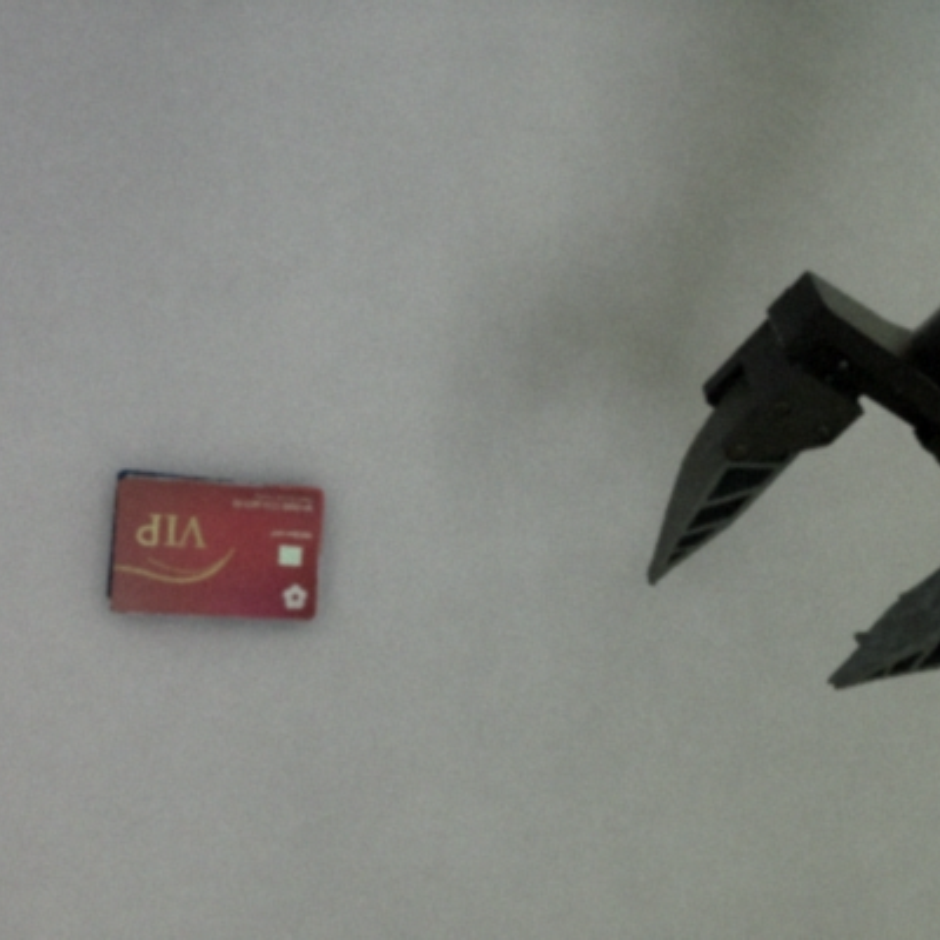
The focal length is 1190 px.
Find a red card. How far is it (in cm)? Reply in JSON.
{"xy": [156, 539], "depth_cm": 48.1}
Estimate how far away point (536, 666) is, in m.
0.539
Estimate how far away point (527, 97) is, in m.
0.571
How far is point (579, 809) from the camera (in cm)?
53.7
